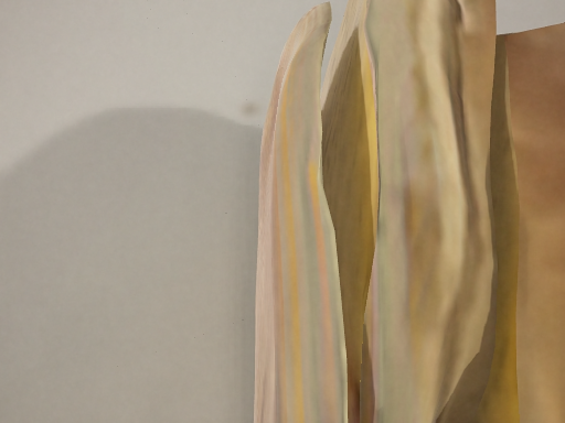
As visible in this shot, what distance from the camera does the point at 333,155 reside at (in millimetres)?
100

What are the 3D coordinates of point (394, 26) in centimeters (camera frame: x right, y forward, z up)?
(1.4, 7.0, 2.3)

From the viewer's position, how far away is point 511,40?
8.4 centimetres

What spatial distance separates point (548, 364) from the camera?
0.06m

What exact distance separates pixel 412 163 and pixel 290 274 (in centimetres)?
1.8

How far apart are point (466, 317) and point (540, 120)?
0.101 ft

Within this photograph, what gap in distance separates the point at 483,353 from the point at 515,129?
31 millimetres

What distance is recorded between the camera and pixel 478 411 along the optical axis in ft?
0.24

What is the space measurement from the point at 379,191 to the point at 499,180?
0.03m

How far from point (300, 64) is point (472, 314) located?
0.04 meters

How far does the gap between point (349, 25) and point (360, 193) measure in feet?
0.21

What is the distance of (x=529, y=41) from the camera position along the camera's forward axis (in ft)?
0.27

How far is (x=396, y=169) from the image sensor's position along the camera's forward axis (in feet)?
0.20

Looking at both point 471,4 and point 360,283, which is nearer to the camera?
point 360,283

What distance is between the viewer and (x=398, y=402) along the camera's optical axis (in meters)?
0.05

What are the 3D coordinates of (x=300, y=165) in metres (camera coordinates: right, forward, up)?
(0.002, 0.060, 0.005)

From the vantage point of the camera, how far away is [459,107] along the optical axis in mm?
75

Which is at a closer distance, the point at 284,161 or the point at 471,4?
the point at 284,161

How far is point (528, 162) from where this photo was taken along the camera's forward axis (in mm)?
72

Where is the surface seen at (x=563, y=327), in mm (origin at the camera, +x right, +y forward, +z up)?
(32, 63, -13)
